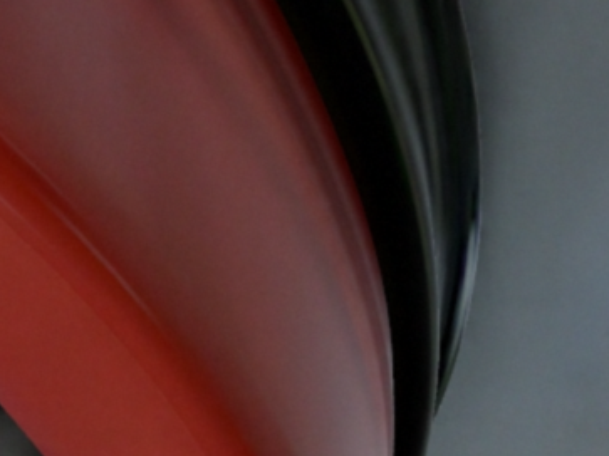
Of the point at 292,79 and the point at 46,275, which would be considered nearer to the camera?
the point at 46,275

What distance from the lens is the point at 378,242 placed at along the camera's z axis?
14.0cm

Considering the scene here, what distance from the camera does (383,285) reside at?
0.470 ft

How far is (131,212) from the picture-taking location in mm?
87

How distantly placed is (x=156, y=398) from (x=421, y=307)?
5.8cm

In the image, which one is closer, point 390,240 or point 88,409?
point 88,409

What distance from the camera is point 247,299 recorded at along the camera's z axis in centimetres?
9.7

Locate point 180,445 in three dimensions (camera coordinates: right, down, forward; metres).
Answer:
(-0.008, 0.014, 0.093)

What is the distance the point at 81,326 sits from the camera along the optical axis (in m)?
0.088

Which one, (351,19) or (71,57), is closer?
(71,57)

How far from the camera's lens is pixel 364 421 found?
122 millimetres

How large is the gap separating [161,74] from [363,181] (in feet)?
0.138

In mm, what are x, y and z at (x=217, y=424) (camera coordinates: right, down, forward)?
(-5, 12, 93)

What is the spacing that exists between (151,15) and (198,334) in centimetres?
2.2

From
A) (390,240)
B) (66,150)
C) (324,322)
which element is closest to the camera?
(66,150)

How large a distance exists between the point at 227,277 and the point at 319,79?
0.125 ft

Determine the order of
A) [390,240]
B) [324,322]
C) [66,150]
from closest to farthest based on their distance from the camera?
1. [66,150]
2. [324,322]
3. [390,240]

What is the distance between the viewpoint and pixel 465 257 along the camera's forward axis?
0.566 ft

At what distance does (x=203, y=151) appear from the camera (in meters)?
0.098

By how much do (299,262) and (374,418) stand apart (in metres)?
0.024

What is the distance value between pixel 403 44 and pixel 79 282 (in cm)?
6.8

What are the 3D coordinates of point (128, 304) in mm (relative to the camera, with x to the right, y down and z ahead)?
(-10, 4, 87)

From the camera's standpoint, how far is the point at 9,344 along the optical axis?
0.292ft
